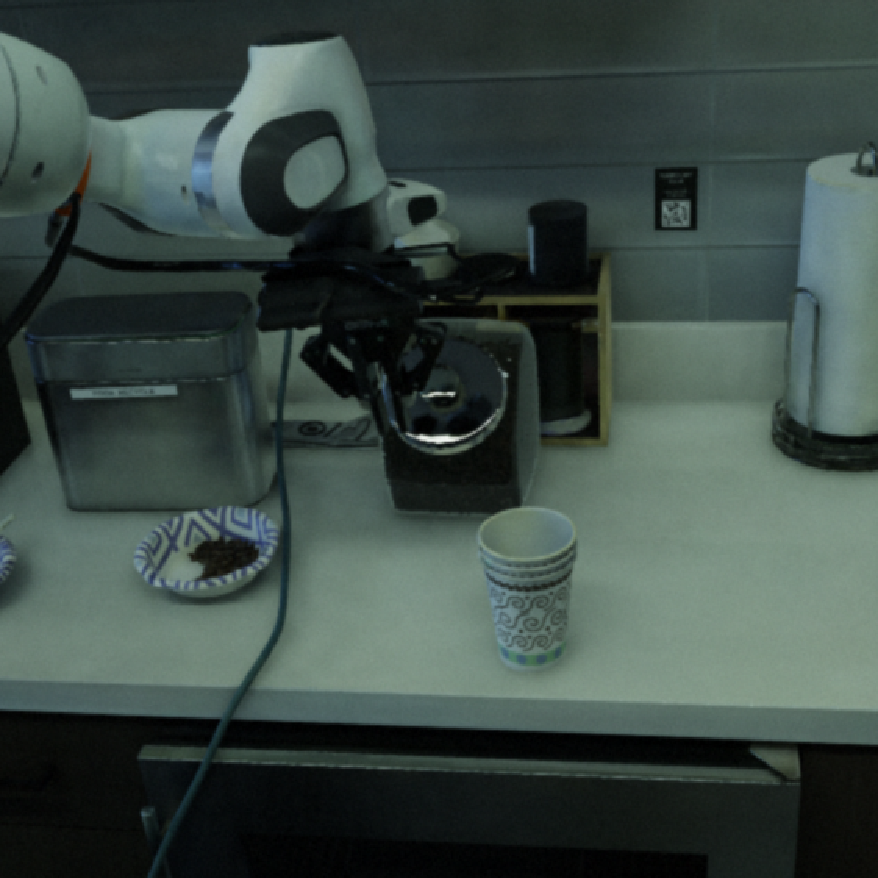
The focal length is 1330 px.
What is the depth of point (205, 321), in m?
1.438
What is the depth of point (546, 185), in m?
1.591
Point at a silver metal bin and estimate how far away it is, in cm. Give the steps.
Pixel: (157, 425)
Edge pixels: (42, 410), (266, 394)
Size in pixels = sqrt((266 - 42)^2 + (410 - 394)^2) = 225 px
Actual size: about 24.7 cm
Distance from the camera = focal length * actual size / size in pixels = 1330 * 24.7 / 225 = 146.0 cm
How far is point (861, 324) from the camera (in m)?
1.429
